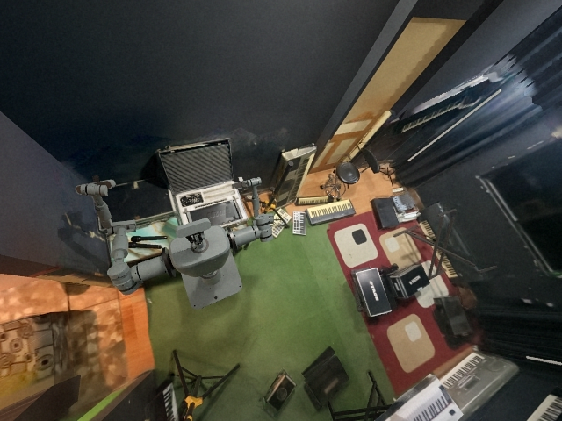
The depth of the open case located at (x=189, y=163) is 1.74 m.
The depth of the white mini keyboard located at (x=298, y=218) is 2.98 m.
The depth of the small black speaker located at (x=280, y=388) is 2.14 m.
The depth of the black stool located at (x=351, y=172) is 2.84 m.
The depth of the black case located at (x=371, y=283) is 2.64 m.
The depth of the spot at pixel (x=184, y=384) is 1.72 m.
